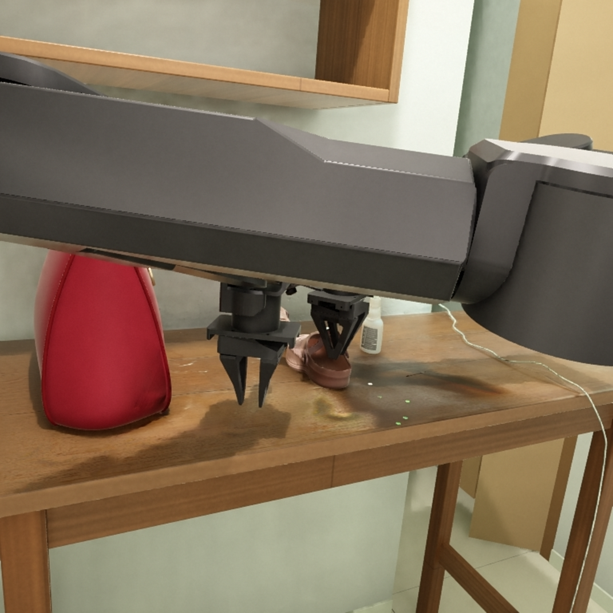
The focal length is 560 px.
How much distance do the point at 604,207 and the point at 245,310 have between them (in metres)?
0.408

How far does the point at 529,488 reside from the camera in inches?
71.53

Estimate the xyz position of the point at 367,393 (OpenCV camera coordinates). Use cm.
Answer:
(9.1, 12.9, 83.3)

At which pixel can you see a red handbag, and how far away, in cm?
(112, 339), 65.2 cm

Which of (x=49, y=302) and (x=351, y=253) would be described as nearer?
(x=351, y=253)

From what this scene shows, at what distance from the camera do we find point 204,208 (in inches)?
12.21

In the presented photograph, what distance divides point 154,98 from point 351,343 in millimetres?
556

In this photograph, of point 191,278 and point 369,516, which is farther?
point 369,516

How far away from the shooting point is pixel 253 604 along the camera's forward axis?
1358 millimetres

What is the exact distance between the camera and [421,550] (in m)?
1.839

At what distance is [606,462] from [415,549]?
996 millimetres

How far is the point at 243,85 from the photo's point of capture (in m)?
0.762

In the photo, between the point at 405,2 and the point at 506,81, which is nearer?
the point at 405,2

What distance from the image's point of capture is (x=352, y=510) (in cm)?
141.0

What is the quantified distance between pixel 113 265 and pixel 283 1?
0.640 m

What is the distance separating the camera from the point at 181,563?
1239mm

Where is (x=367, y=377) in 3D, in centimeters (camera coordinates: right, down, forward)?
(9.7, 11.4, 89.1)

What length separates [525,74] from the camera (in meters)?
1.826
